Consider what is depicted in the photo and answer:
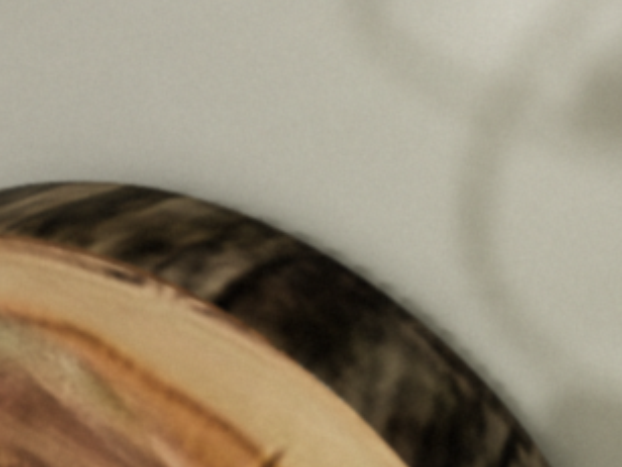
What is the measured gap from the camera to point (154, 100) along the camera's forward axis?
0.253 metres

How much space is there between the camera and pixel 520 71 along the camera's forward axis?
0.203m

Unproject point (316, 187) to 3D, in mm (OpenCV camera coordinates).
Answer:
(3, -13, 237)

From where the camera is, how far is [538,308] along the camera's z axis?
216 mm

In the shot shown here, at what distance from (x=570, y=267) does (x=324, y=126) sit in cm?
8.1

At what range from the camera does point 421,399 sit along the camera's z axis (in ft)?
0.646

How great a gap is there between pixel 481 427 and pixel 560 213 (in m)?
0.063

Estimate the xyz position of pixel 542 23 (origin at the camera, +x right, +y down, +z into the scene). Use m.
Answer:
(0.059, -0.052, 0.198)

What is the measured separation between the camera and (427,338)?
222 millimetres

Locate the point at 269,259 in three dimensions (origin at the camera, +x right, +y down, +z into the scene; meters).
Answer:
(-0.010, 0.008, 0.220)

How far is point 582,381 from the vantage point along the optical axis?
0.708 feet

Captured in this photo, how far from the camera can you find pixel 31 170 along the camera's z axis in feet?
0.919

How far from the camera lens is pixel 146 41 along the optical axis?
0.817 feet

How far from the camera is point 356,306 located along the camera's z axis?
0.216m
